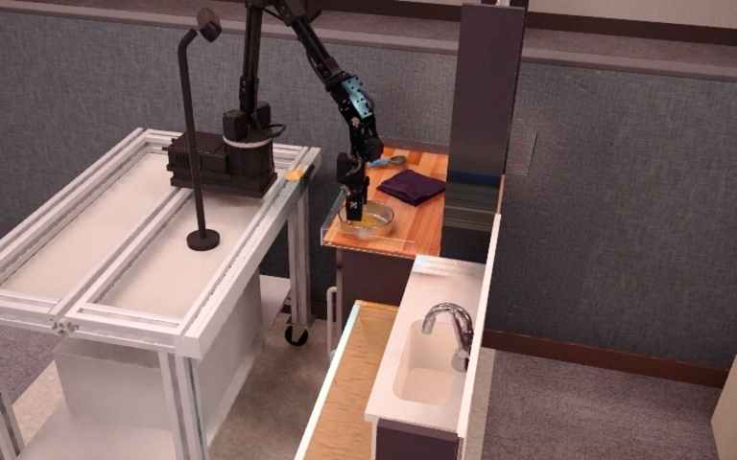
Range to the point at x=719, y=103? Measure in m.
1.42 m
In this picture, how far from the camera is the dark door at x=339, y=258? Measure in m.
1.27 m
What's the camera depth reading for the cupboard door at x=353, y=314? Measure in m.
1.26 m
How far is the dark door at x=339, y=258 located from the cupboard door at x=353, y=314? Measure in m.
0.10 m
